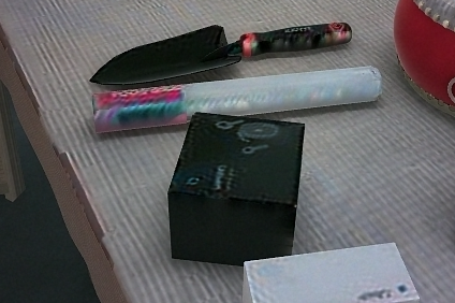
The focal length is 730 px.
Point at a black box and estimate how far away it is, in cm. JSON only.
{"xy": [235, 224], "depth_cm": 59.1}
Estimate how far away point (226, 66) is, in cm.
83.2
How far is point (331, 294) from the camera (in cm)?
52.5
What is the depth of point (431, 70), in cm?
77.1
